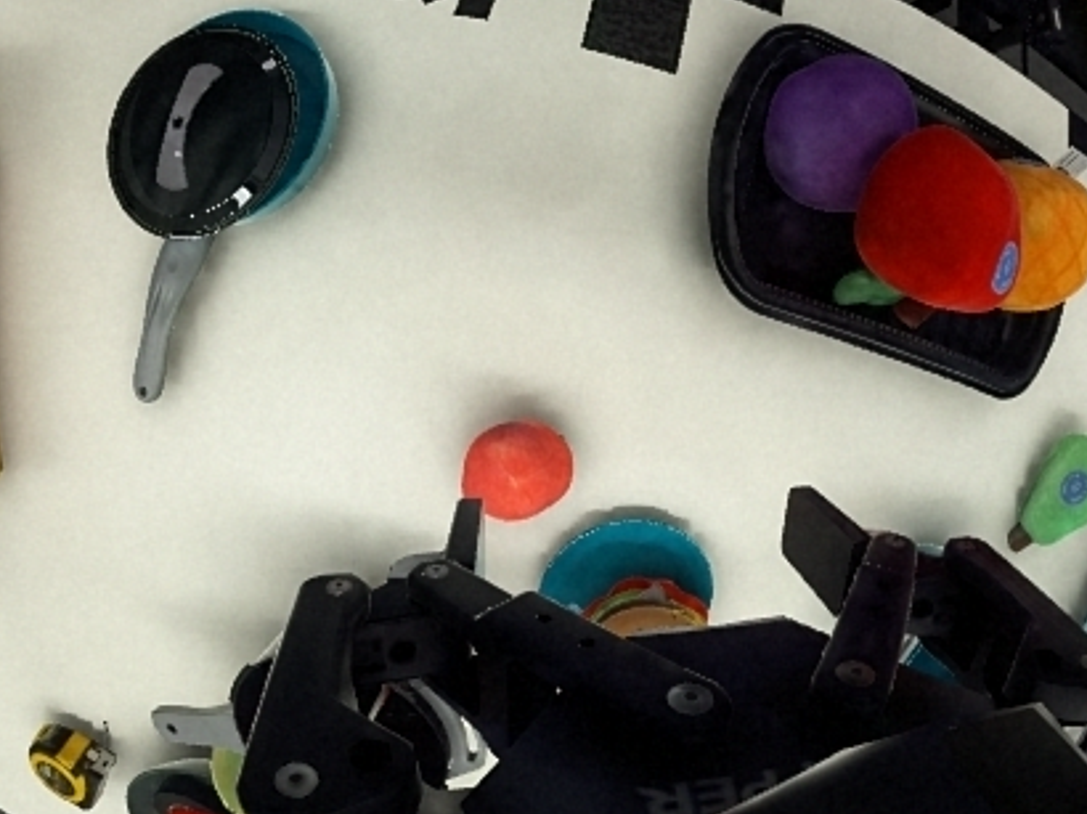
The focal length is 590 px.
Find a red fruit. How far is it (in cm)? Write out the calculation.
Location: (502, 462)
Endpoints: (463, 470), (572, 470)
Apparent span = 572 − 463 = 109 px
True span ≈ 5.0 cm
Distance from the camera = focal length × true span ÷ apparent span = 590 × 5.0 ÷ 109 = 27.1 cm
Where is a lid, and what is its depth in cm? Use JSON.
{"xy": [163, 152], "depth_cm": 22.6}
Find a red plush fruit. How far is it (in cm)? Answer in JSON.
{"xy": [923, 186], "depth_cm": 17.7}
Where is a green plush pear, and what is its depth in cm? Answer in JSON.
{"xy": [1064, 481], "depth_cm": 27.4}
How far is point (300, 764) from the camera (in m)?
0.06
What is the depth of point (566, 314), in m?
0.29
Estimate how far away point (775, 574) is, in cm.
32.3
